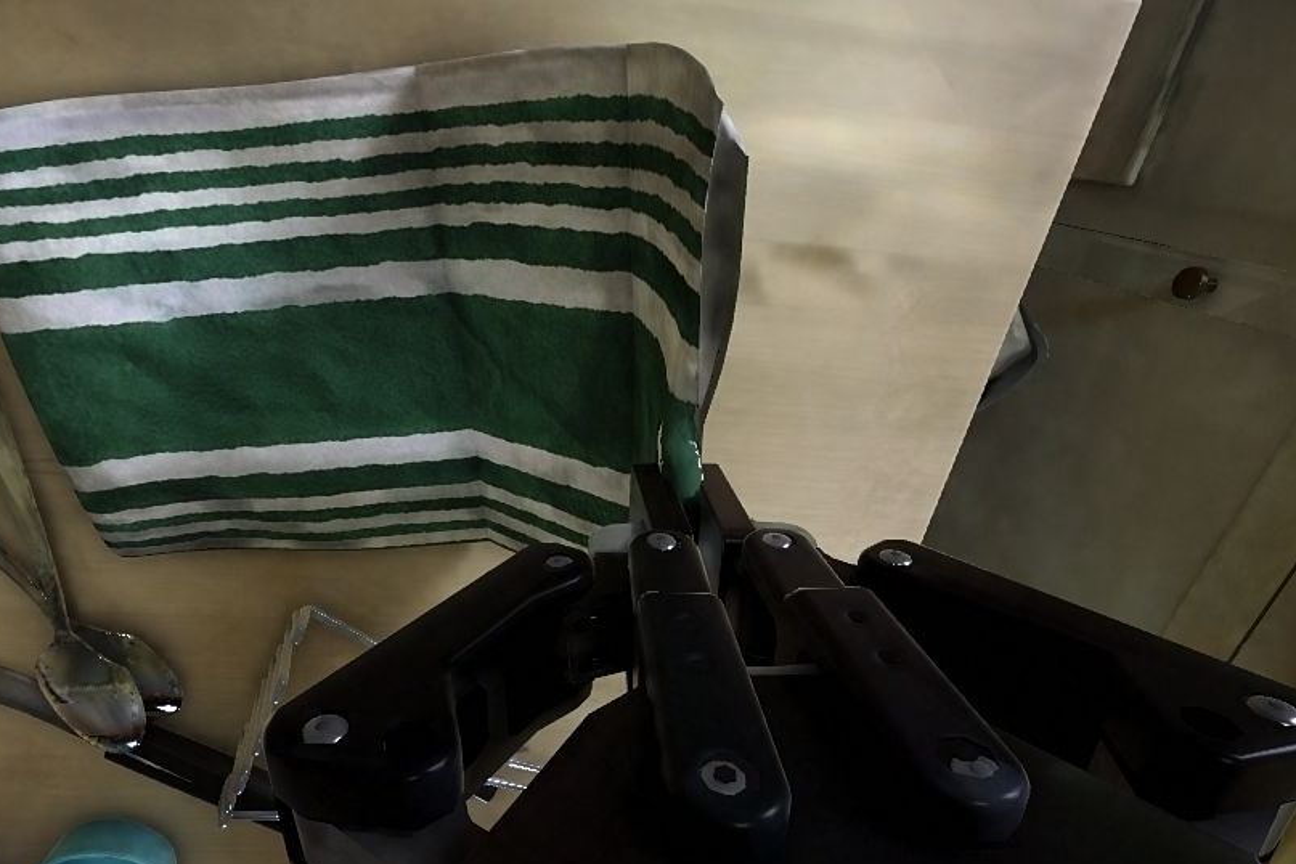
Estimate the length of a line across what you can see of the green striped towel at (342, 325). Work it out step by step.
Actual size ≈ 17.8 cm
Opposite edges: (325, 77), (359, 550)
Size in the image = √((359 − 325)² + (550 − 77)²) = 474 px
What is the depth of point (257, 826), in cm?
41.0
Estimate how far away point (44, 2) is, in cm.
22.6
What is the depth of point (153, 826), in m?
0.403
